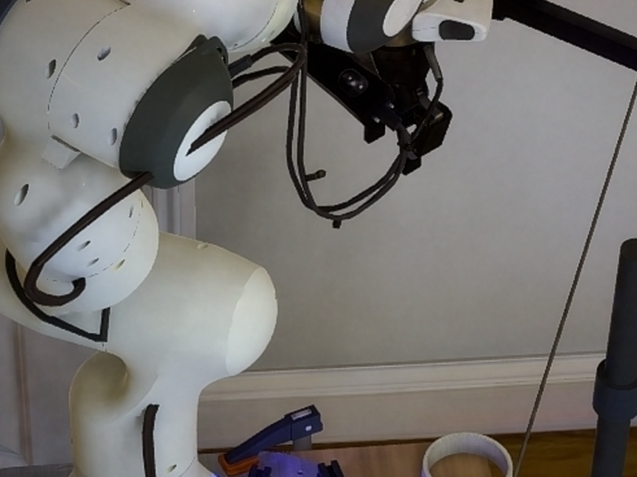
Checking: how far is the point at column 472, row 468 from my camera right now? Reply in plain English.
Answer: About 2.78 m from the camera.
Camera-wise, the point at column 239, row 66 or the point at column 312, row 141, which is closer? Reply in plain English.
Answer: Going with the point at column 239, row 66.
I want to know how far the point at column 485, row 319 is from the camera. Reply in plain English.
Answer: 3.72 m from the camera.
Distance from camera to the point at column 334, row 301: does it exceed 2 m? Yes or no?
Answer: yes
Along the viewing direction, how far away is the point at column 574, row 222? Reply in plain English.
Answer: It's roughly 3.61 m from the lens.
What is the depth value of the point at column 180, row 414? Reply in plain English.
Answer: Somewhere near 2.46 m.
